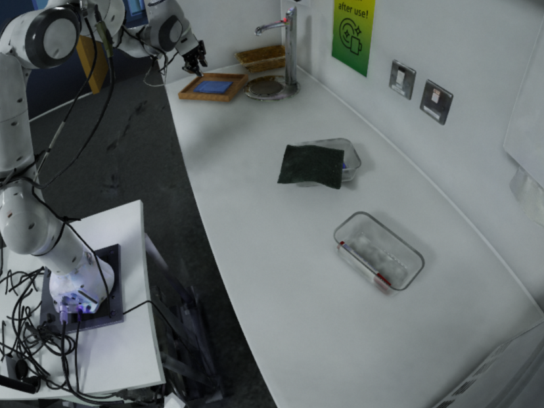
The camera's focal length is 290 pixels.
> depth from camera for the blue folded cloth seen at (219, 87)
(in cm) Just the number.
104.1
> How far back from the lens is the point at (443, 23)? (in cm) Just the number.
45.1
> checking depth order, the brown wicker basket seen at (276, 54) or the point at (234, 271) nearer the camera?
point at (234, 271)
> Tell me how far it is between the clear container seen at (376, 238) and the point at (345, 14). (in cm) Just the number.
67.9
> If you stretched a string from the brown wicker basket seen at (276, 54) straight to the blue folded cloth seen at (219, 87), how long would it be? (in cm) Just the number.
39.9
